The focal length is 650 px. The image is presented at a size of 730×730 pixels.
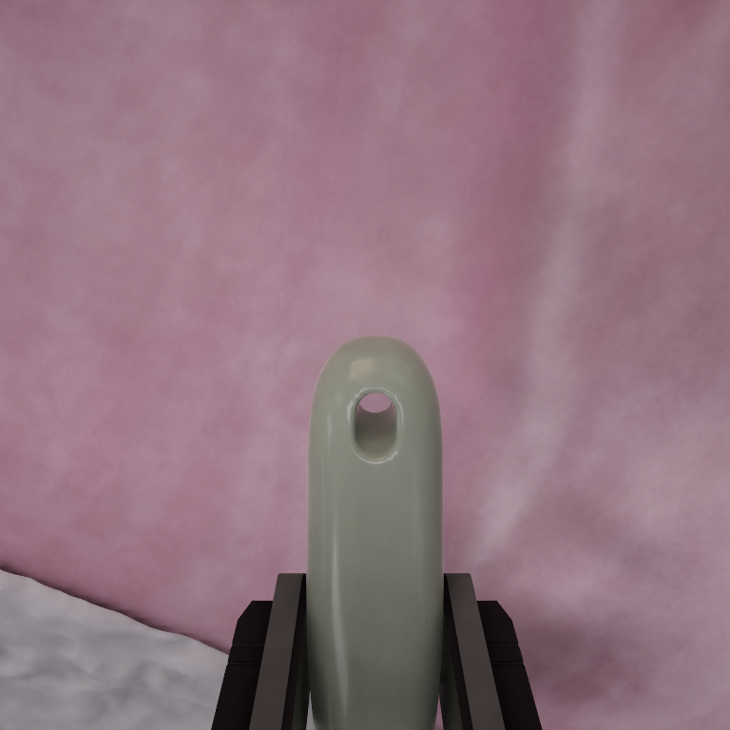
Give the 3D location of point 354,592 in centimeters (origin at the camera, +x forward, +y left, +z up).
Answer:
(11.6, 0.2, -4.1)

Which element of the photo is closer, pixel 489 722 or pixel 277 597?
pixel 489 722

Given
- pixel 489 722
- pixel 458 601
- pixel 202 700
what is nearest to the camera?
pixel 489 722

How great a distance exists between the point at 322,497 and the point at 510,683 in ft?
0.151

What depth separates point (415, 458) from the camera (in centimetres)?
11.5

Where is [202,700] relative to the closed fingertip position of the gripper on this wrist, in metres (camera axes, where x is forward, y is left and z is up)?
(0.116, 0.064, -0.075)

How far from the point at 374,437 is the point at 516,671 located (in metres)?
0.049

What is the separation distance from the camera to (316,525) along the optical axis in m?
0.118

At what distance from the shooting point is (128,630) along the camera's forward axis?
0.775 feet

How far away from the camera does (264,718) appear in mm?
103

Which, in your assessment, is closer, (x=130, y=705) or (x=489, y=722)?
(x=489, y=722)

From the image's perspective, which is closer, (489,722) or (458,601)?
(489,722)

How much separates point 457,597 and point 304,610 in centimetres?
3.0

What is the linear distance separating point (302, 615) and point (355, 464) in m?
0.032

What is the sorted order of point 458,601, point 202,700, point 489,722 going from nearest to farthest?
1. point 489,722
2. point 458,601
3. point 202,700

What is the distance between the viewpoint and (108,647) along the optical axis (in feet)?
0.786

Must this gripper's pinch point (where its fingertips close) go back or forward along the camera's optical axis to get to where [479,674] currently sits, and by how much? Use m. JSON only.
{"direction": "back", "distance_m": 0.022}

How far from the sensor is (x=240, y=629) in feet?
0.407

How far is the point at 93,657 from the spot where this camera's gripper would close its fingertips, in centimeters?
15.6

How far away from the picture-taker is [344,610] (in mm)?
117

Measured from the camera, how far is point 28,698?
25.4 centimetres

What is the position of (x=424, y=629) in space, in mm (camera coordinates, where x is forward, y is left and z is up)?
(118, -11, -48)

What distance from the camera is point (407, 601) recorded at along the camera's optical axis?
11.6cm

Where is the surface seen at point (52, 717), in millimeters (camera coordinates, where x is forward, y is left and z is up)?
(257, 123, -139)

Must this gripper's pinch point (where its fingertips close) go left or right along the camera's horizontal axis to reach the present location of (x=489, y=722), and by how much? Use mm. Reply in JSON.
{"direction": "right", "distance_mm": 18}

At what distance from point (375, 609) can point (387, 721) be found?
22 millimetres

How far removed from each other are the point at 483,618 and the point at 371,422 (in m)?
0.044
